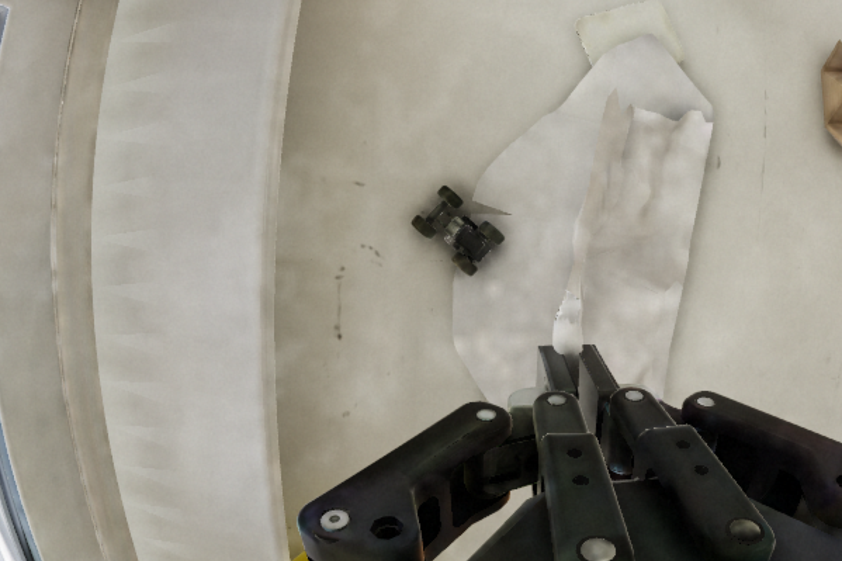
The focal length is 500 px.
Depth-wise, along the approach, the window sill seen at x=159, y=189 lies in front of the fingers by 0.010 m.
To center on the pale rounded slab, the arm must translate right.
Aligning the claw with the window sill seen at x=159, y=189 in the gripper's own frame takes 0.149 m to the left and 0.067 m up.
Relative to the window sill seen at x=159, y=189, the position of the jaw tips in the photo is lower.
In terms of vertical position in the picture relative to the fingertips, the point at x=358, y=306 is further up.
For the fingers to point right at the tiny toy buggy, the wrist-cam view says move up.
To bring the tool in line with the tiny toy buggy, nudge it left.
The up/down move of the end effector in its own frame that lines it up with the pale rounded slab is 0.135 m up.
